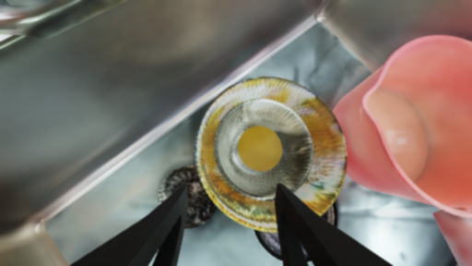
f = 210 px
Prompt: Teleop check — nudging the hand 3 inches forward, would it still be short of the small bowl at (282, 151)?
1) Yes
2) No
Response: 1

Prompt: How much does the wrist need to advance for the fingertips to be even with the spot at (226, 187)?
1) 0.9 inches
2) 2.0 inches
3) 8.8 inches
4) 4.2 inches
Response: 4

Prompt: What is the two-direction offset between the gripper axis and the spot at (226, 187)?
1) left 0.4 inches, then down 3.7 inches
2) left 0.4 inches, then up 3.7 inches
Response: 1

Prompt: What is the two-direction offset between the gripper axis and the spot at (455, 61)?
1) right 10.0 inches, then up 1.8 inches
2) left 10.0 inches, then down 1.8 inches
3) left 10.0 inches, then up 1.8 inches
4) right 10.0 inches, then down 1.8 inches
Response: 1

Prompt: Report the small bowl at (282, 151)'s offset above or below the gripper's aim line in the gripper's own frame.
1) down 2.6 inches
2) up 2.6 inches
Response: 1

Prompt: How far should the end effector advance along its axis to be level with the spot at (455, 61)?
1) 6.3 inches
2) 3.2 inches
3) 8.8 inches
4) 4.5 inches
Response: 1

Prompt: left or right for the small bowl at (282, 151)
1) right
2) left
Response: 1

